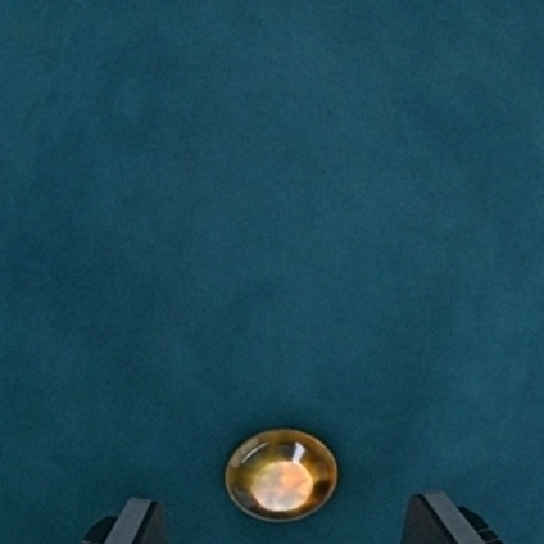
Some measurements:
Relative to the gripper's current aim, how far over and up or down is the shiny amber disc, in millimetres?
Left 3 mm and up 3 mm.

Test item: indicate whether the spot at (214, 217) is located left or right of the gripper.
Left.

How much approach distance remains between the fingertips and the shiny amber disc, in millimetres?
18 mm.

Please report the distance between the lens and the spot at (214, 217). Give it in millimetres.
102 mm.

